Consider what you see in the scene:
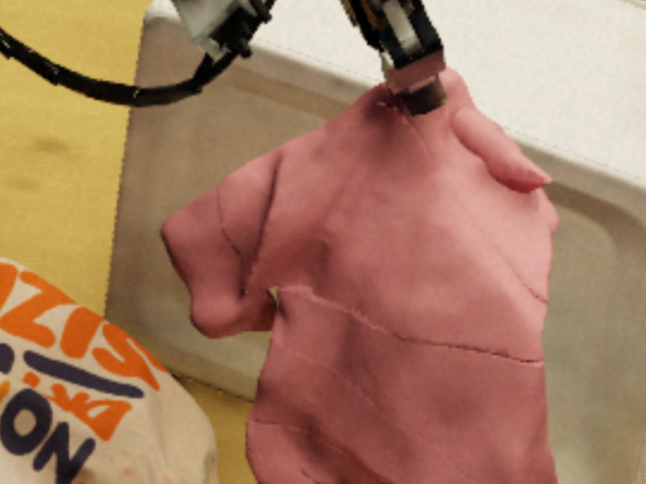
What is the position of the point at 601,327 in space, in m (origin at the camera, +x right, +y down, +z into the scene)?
(0.167, 0.051, 2.383)

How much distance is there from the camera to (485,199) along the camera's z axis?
2.122 meters

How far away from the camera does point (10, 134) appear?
272.2cm

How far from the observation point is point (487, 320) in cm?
209.1

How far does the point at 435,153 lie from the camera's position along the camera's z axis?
212.0cm

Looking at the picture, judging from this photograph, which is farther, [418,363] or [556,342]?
[556,342]

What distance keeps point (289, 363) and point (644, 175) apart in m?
0.282

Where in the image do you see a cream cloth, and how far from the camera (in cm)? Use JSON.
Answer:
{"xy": [41, 394], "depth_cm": 239.2}

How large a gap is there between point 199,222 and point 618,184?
29.4 centimetres

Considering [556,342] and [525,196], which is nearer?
[525,196]

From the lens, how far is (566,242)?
7.749 ft

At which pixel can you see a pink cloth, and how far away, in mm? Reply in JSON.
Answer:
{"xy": [435, 346], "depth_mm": 2103}

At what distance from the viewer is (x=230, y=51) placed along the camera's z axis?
195.0 centimetres

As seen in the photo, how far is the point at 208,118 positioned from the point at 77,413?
0.196 meters

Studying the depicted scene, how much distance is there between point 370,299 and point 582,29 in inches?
14.22

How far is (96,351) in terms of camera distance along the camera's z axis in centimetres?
244.2

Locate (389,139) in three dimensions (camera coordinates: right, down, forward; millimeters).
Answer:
(36, -55, 2125)

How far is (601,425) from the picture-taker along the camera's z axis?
242.2cm
